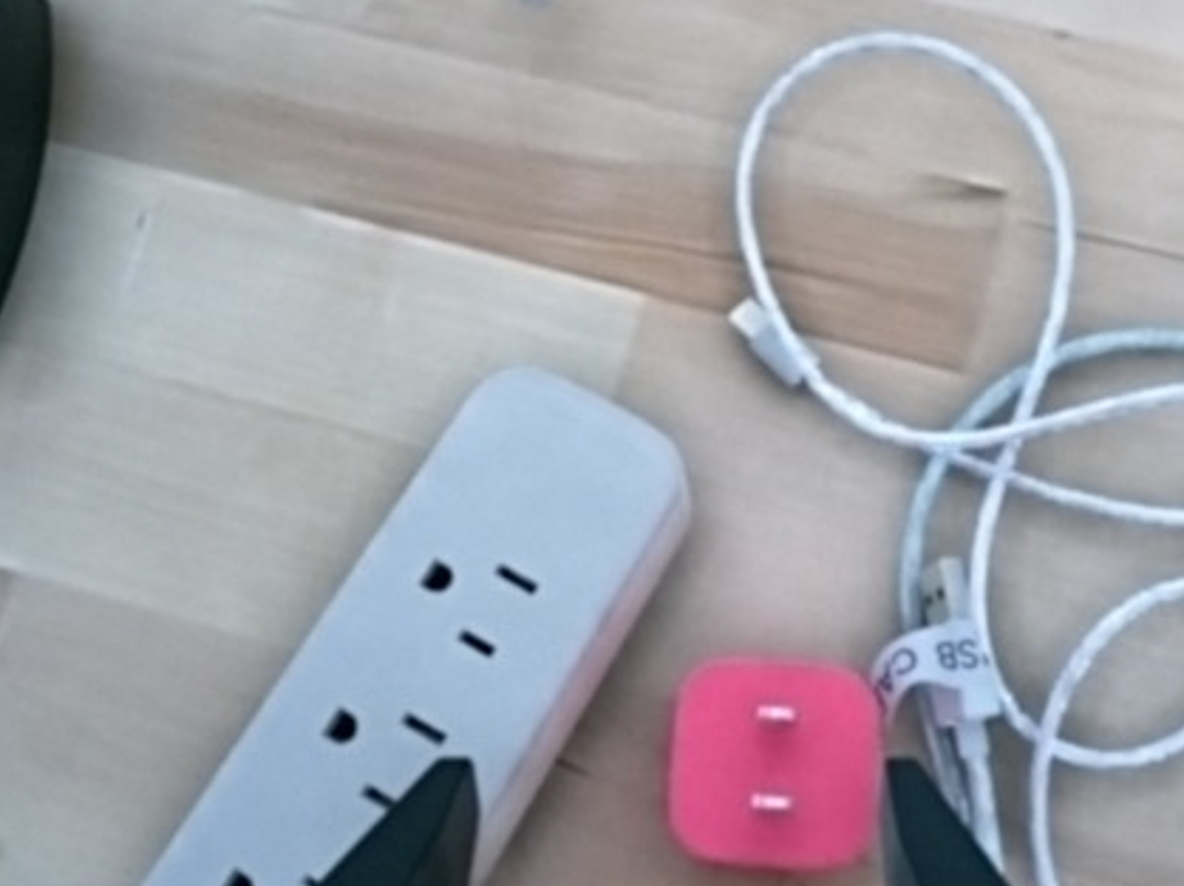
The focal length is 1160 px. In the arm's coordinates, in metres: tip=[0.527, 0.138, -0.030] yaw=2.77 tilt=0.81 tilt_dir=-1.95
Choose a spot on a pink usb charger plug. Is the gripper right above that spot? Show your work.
Pink usb charger plug: pixel (811, 728)
Where the gripper would land: (694, 795)
Gap right in the picture ≈ 0.018 m
Gap up in the picture ≈ 0.010 m
Picture right, in the arm's axes = (cos(yaw), sin(yaw)) = (cos(2.77), sin(2.77)) = (-0.932, 0.363)
Picture up, in the arm's axes = (-sin(yaw), cos(yaw)) = (-0.363, -0.932)
Move = gap right × picture right + gap up × picture up = 0.018 × (-0.932, 0.363) + 0.010 × (-0.363, -0.932) = (-0.020, -0.003) m
New position = tip + move = (0.527, 0.138) + (-0.020, -0.003) = (0.507, 0.135) m
Length of the move = √((-0.020)² + (-0.003)²) = 0.02022 m
Lined up (within 0.02 m)? 0.02022 ≥ 0.02, so no
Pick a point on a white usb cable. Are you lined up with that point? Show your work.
White usb cable: pixel (760, 329)
Where the gripper would land: (694, 795)
Gap right in the picture ≈ 0.011 m
Gap up in the picture ≈ 0.093 m
Picture right, in the arm's axes = (cos(yaw), sin(yaw)) = (cos(2.77), sin(2.77)) = (-0.932, 0.363)
Picture up, in the arm's axes = (-sin(yaw), cos(yaw)) = (-0.363, -0.932)
Move = gap right × picture right + gap up × picture up = 0.011 × (-0.932, 0.363) + 0.093 × (-0.363, -0.932) = (-0.044, -0.083) m
New position = tip + move = (0.527, 0.138) + (-0.044, -0.083) = (0.483, 0.055) m
Length of the move = √((-0.044)² + (-0.083)²) = 0.094 m
Lined up (within 0.02 m)? 0.094 ≥ 0.02, so no
